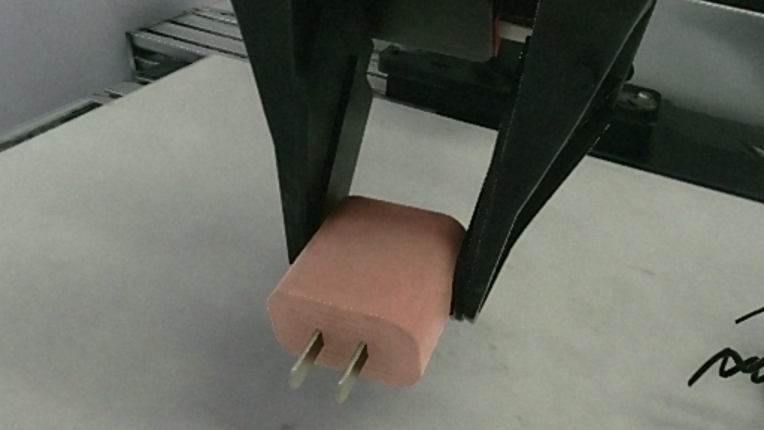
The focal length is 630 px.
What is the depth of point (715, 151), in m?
0.447
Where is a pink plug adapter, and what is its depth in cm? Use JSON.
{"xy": [370, 266], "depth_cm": 16.2}
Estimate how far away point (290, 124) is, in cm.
16.0
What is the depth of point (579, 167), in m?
0.406
